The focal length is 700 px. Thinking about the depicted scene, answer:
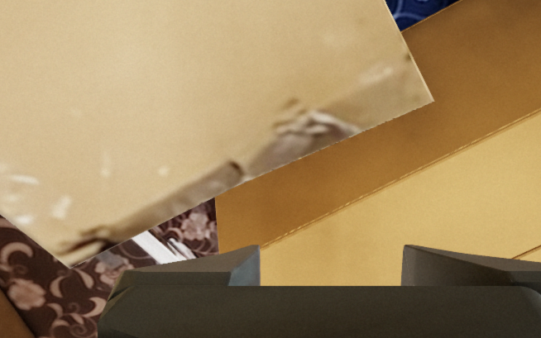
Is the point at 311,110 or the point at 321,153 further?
the point at 321,153

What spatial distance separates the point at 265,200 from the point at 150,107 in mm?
94

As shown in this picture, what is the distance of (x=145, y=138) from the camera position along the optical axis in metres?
0.29

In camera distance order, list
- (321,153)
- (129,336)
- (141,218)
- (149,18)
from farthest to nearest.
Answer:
(321,153)
(141,218)
(149,18)
(129,336)

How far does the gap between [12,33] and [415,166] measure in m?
0.18

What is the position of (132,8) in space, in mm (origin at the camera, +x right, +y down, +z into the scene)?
(-51, -60, 262)

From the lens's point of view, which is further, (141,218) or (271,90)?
(141,218)

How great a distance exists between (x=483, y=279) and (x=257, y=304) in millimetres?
44

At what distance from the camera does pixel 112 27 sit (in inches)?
10.42

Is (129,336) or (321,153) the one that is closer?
(129,336)

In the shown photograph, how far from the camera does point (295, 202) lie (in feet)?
1.12

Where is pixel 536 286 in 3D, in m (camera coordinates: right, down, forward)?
(0.043, 0.019, 0.113)

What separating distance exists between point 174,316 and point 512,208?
26.0 centimetres

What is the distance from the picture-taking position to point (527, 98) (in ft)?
1.03

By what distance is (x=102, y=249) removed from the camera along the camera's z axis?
0.32m

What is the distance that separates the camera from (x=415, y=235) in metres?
0.33

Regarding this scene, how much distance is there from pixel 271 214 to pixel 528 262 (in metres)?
0.22

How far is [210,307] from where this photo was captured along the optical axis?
108mm

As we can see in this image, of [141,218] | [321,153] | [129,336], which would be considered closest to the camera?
[129,336]

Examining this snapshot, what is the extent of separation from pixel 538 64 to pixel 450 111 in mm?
45

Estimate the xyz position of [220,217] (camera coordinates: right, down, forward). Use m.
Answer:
(-0.026, 0.025, 0.365)

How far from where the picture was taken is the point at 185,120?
0.952ft

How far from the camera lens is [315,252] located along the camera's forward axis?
33.3cm
